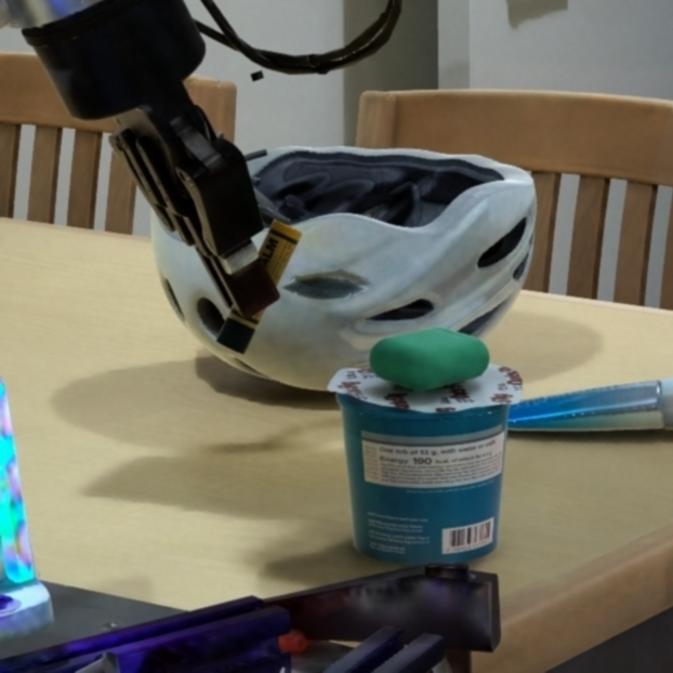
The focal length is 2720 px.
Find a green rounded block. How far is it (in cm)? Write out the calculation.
Pixel: (423, 370)
Endpoints: (373, 371), (486, 346)
Apparent size = √((486 - 373)² + (371 - 346)²) = 116 px
Real size ≈ 5.7 cm
Distance = focal length · real size / apparent size = 2720 · 5.7 / 116 = 133.7 cm
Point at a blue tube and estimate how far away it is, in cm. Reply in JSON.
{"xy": [601, 406], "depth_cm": 155.4}
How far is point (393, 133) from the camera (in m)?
2.25
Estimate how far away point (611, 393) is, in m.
1.56
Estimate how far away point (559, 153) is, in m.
2.18
